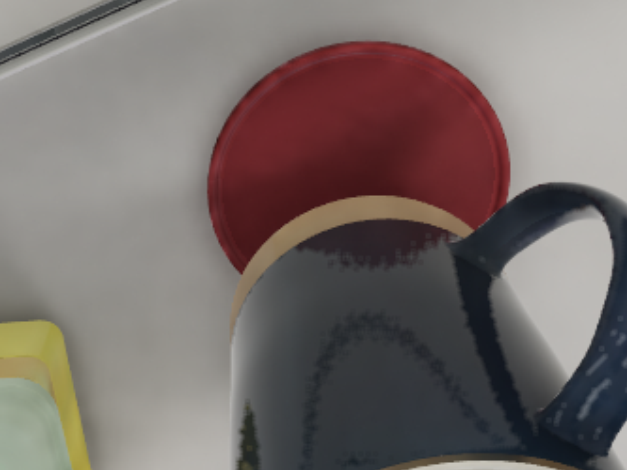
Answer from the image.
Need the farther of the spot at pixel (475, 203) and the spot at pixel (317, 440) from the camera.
spot at pixel (475, 203)
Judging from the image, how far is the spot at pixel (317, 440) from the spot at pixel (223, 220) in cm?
11.6
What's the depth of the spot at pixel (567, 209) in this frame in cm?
17.6
